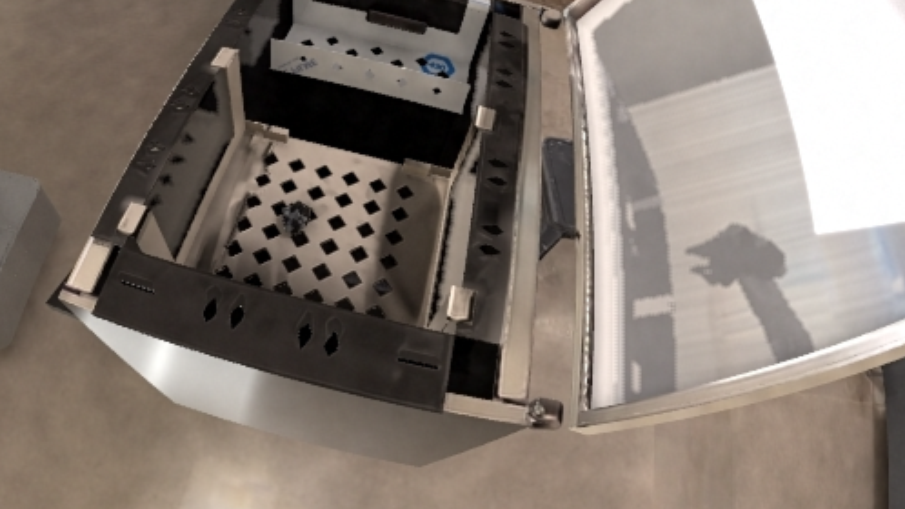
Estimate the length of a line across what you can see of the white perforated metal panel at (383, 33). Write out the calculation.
True size ≈ 23.2 cm
Edge pixels: (292, 12), (472, 55)
Apparent size = √((472 − 292)² + (55 − 12)²) = 185 px
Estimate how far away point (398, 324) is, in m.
0.348
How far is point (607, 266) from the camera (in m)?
0.392
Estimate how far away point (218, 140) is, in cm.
50.6
